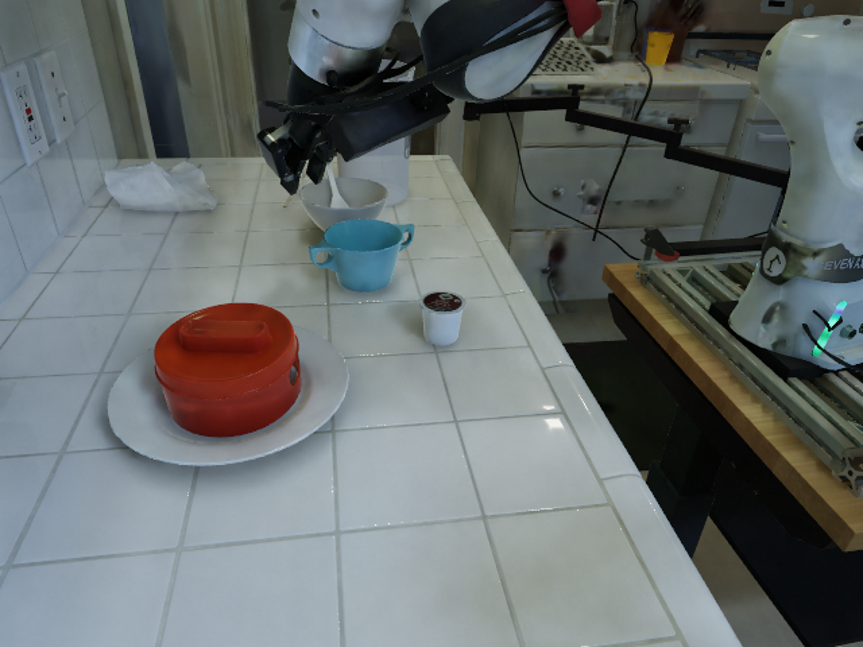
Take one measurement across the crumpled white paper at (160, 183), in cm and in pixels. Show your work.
True span ≈ 6.7 cm
Edge pixels: (160, 167), (162, 211)
Apparent span = √((162 - 160)² + (211 - 167)²) = 44 px
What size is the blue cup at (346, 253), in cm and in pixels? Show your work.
True span ≈ 10.7 cm
Edge pixels: (308, 249), (397, 259)
Apparent span = √((397 - 308)² + (259 - 249)²) = 90 px
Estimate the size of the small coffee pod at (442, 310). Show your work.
True span ≈ 5.9 cm
Edge pixels: (442, 291), (442, 344)
Apparent span = 344 - 291 = 53 px
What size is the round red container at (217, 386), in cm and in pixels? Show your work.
True span ≈ 11.4 cm
Edge pixels: (163, 388), (299, 350)
Apparent span = √((299 - 163)² + (388 - 350)²) = 141 px
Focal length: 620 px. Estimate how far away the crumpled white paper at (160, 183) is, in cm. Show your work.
Depth = focal length · true span / apparent span = 620 · 6.7 / 44 = 94.4 cm
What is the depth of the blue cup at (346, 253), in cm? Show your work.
Depth = focal length · true span / apparent span = 620 · 10.7 / 90 = 73.7 cm
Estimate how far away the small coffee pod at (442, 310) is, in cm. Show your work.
Depth = focal length · true span / apparent span = 620 · 5.9 / 53 = 69.0 cm
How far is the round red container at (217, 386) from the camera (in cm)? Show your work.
Depth = focal length · true span / apparent span = 620 · 11.4 / 141 = 50.1 cm
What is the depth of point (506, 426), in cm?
56.6
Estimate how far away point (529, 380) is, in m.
0.63
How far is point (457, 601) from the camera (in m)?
0.42
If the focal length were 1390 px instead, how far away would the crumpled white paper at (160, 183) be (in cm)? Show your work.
Depth = focal length · true span / apparent span = 1390 · 6.7 / 44 = 211.7 cm
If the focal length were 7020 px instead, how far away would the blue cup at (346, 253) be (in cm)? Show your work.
Depth = focal length · true span / apparent span = 7020 · 10.7 / 90 = 834.6 cm
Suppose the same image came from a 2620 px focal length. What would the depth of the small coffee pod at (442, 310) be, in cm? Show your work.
Depth = focal length · true span / apparent span = 2620 · 5.9 / 53 = 291.7 cm
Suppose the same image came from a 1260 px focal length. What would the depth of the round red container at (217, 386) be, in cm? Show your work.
Depth = focal length · true span / apparent span = 1260 · 11.4 / 141 = 101.9 cm
